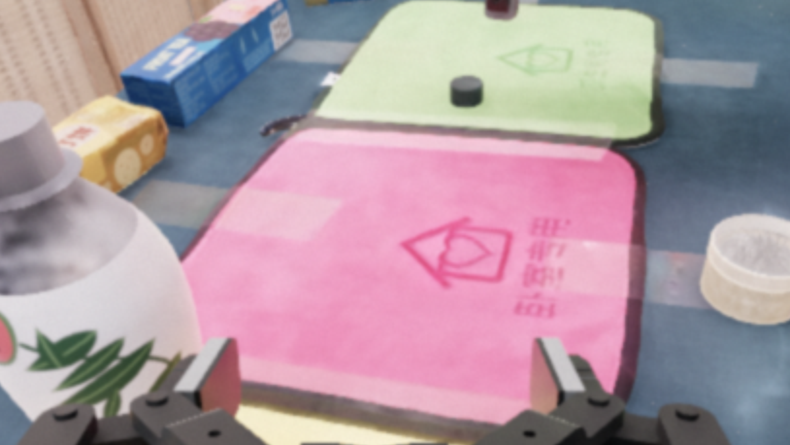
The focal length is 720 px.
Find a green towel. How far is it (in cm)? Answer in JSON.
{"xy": [614, 61], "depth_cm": 67.4}
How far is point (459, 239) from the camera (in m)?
0.48
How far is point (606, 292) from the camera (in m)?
0.44
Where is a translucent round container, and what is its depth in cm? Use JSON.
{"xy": [789, 308], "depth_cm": 40.4}
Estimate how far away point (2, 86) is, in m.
1.01
